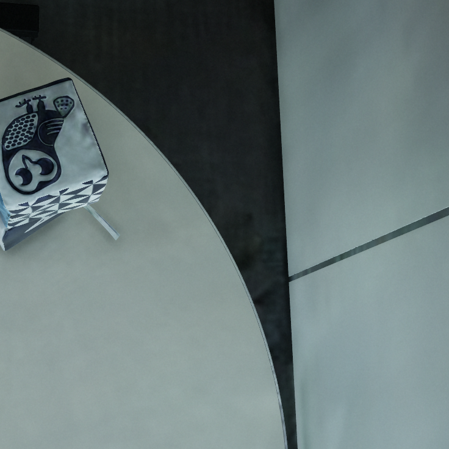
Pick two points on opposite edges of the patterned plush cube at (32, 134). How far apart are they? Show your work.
True size ≈ 10.0 cm
Endpoints: (18, 92), (59, 212)
Size in the image = √((59 - 18)² + (212 - 92)²) = 127 px
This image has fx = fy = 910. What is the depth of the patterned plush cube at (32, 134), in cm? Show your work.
Depth = focal length × true size / size in the image = 910 × 10.0 / 127 = 71.7 cm
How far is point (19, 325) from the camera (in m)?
0.79
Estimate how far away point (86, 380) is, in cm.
79.9
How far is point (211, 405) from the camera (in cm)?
82.0
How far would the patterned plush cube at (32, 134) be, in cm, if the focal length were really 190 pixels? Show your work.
Depth = focal length × true size / size in the image = 190 × 10.0 / 127 = 15.0 cm
